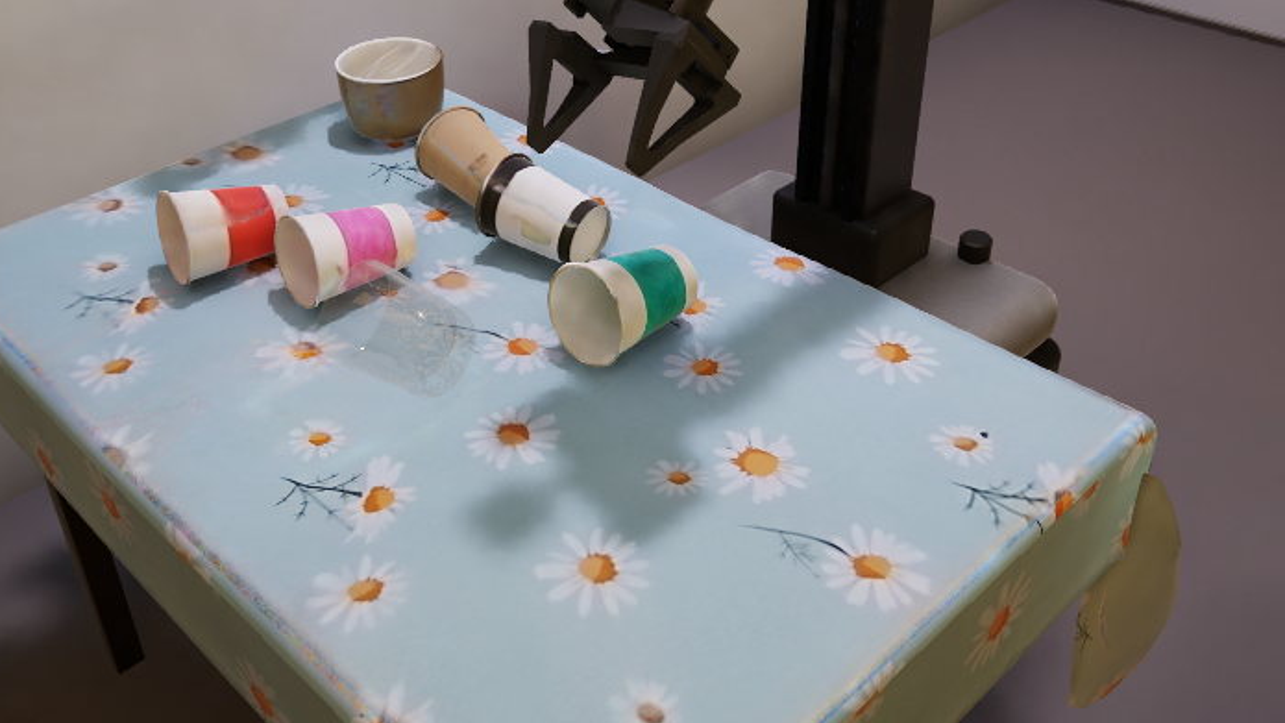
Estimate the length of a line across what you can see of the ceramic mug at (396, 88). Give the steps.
Real size ≈ 9.9 cm
Opposite edges: (340, 92), (445, 85)
Size in the image = √((445 − 340)² + (92 − 85)²) = 105 px
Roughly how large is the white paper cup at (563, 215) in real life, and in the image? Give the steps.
Real size ≈ 11.2 cm
Opposite edges: (480, 186), (609, 231)
Size in the image = √((609 − 480)² + (231 − 186)²) = 137 px
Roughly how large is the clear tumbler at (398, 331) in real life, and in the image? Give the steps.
Real size ≈ 11.1 cm
Opposite edges: (327, 296), (467, 366)
Size in the image = √((467 − 327)² + (366 − 296)²) = 157 px
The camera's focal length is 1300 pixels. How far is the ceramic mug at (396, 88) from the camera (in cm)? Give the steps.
Distance = focal length × real size / size in the image = 1300 × 9.9 / 105 = 122.6 cm
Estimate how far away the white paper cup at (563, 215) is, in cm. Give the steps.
Distance = focal length × real size / size in the image = 1300 × 11.2 / 137 = 106.3 cm
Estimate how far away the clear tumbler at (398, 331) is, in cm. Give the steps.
Distance = focal length × real size / size in the image = 1300 × 11.1 / 157 = 91.9 cm
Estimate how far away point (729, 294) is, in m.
1.01
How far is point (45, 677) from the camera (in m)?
1.35
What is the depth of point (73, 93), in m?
1.44
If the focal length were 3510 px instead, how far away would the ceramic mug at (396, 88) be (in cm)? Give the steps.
Distance = focal length × real size / size in the image = 3510 × 9.9 / 105 = 330.9 cm
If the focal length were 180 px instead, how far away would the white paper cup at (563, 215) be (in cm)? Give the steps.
Distance = focal length × real size / size in the image = 180 × 11.2 / 137 = 14.7 cm
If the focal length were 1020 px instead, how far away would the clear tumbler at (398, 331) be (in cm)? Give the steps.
Distance = focal length × real size / size in the image = 1020 × 11.1 / 157 = 72.1 cm
